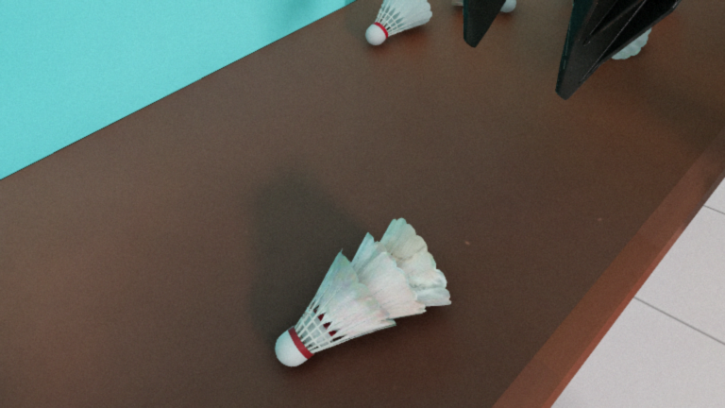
Query: What depth would a depth sensor at the camera report for the surface at 435,191?
Result: 498 mm
Query: Quick one: depth of the white feather shuttlecock located at 411,18?
Result: 694 mm
Query: Which is closer: the surface at 320,168, the surface at 95,274?
Result: The surface at 95,274
Query: Length of the straight line joining the white feather shuttlecock located at 411,18 and the surface at 226,406?
Result: 496 mm
Query: What is the Euclidean distance between the surface at 441,277 and the surface at 95,274?
Result: 270 mm
Query: Straight-line distance, the surface at 279,213 to the surface at 429,34?
Result: 341 mm
Query: How far into the scene is the surface at 429,34, counting from the camera?
Result: 712 mm
